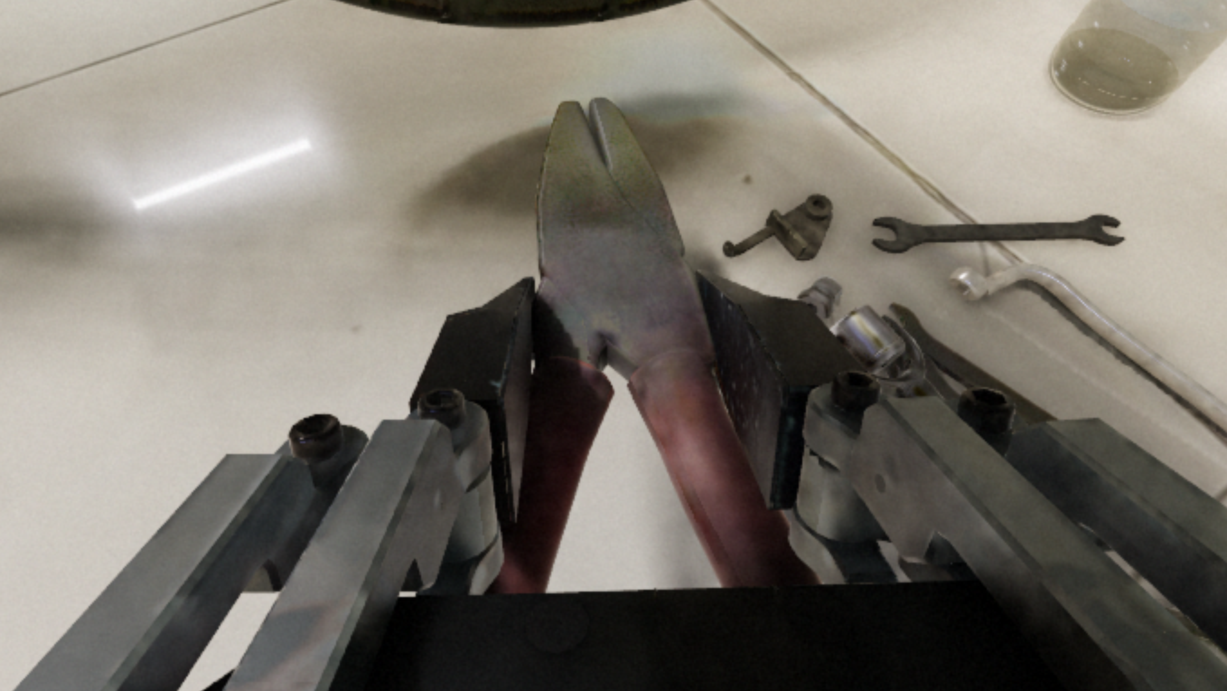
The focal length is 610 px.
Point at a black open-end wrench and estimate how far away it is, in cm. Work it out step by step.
Position in the image: (1039, 230)
Opposite edges: (894, 235), (1105, 231)
Apparent size = sqrt((1105 - 894)^2 + (235 - 231)^2) = 211 px
Real size: about 10.0 cm
Depth = focal length * real size / apparent size = 610 * 10.0 / 211 = 28.9 cm
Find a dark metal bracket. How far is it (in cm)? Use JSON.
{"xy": [805, 236], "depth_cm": 28.9}
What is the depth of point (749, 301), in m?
0.102
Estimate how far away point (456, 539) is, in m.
0.070
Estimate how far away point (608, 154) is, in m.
0.144
